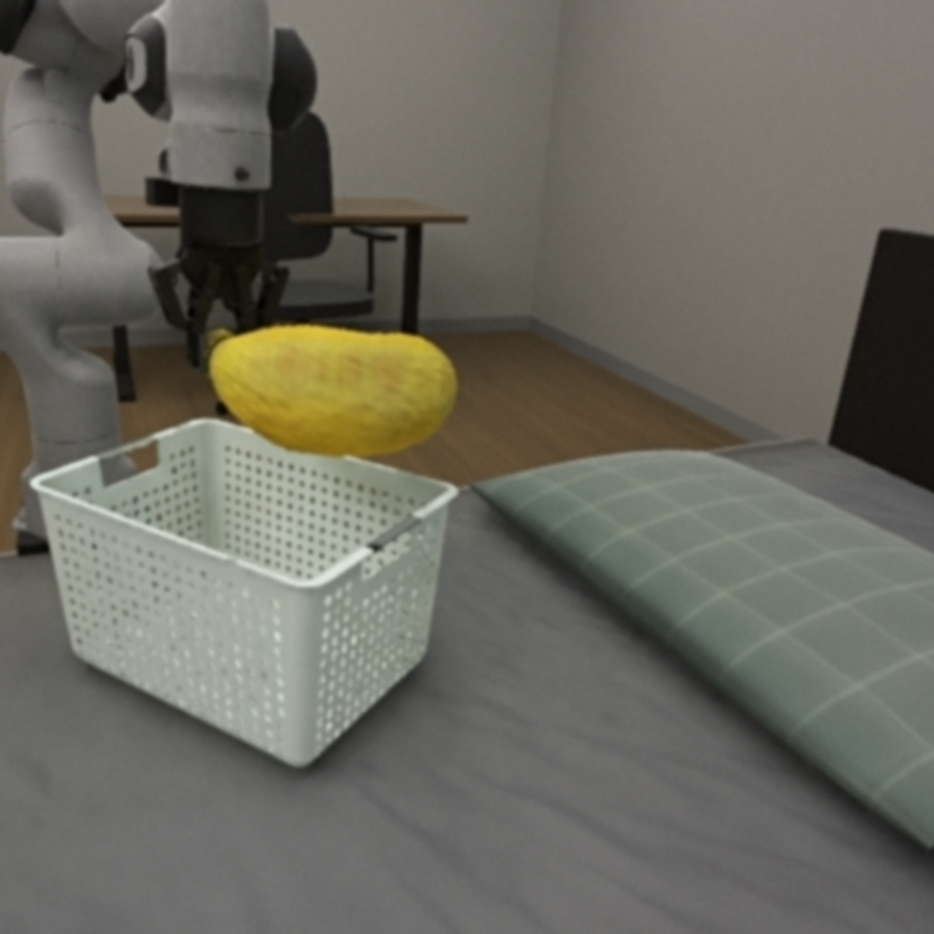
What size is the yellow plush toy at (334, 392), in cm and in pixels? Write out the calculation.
Real span ~ 22.2 cm
Opposite edges: (212, 381), (455, 403)
Apparent span = sqrt((455 - 212)**2 + (403 - 381)**2) = 244 px
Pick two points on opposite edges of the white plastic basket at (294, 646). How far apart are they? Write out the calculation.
Real span ~ 38.9 cm
Opposite edges: (48, 536), (427, 640)
Apparent span = sqrt((427 - 48)**2 + (640 - 536)**2) = 393 px
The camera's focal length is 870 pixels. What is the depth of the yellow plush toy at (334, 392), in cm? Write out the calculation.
Depth = focal length * real span / apparent span = 870 * 22.2 / 244 = 79.2 cm
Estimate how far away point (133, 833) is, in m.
0.706
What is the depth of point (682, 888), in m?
0.677
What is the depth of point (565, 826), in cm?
73.2
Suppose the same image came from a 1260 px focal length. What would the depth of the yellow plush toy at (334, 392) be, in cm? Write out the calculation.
Depth = focal length * real span / apparent span = 1260 * 22.2 / 244 = 114.6 cm
